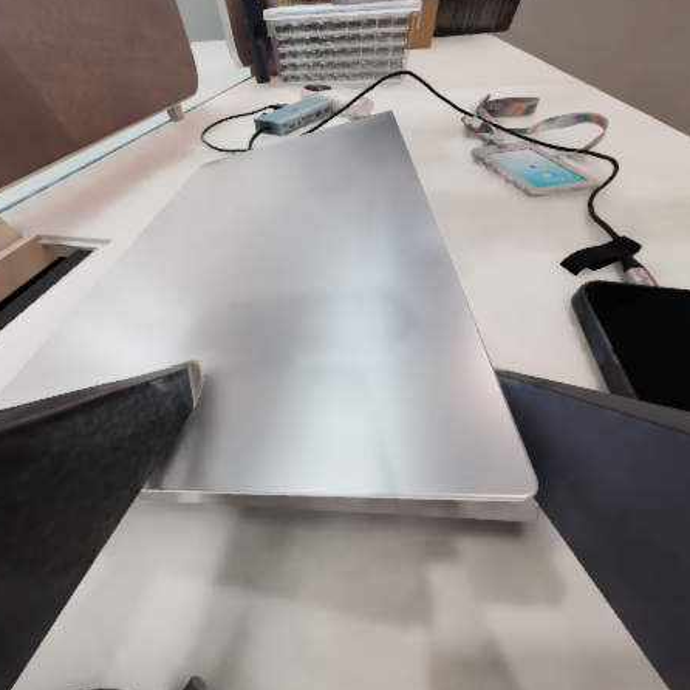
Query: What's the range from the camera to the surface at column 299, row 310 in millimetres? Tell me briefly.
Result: The depth is 100 mm.
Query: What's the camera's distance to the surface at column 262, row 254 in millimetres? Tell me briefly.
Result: It's roughly 129 mm from the lens.
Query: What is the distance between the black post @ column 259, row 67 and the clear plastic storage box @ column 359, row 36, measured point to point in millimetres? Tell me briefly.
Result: Straight line: 247 mm.
